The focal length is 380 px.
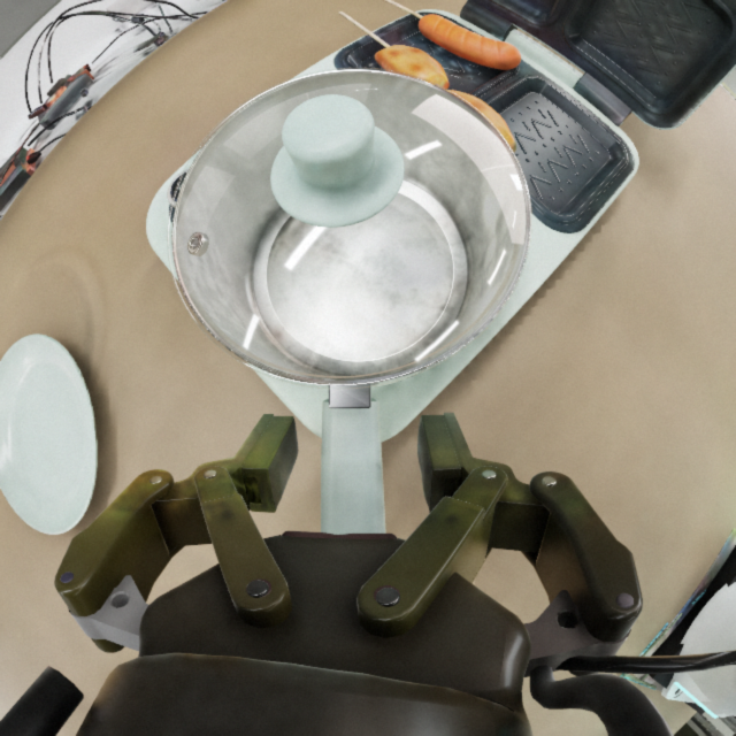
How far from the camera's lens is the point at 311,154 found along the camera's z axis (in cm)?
9.8

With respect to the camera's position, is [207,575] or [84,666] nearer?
[207,575]

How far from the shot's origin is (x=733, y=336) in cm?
26.4

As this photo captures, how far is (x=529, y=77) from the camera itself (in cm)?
23.6

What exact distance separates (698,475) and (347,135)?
15.76 inches

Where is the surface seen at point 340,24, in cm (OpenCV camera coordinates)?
(-3.1, -39.8, 31.1)

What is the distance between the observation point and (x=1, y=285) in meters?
0.306

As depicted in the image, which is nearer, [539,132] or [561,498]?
[561,498]

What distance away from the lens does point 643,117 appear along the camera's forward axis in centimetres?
20.8

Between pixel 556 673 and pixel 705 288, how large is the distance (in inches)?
16.04

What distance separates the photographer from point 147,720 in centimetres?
2.3

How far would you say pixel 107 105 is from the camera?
0.319m

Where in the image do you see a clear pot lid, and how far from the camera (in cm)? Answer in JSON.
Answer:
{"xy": [390, 276], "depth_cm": 12.6}

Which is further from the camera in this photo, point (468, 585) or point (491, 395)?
point (491, 395)

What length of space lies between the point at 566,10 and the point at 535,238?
216 mm

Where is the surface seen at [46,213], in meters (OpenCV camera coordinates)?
(-0.383, -0.184, 0.309)

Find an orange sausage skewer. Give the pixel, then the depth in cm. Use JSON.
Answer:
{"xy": [469, 51], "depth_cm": 23.0}

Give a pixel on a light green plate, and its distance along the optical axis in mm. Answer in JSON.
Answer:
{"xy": [39, 495], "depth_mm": 276}

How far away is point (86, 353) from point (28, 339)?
7.7cm

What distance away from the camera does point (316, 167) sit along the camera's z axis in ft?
0.335
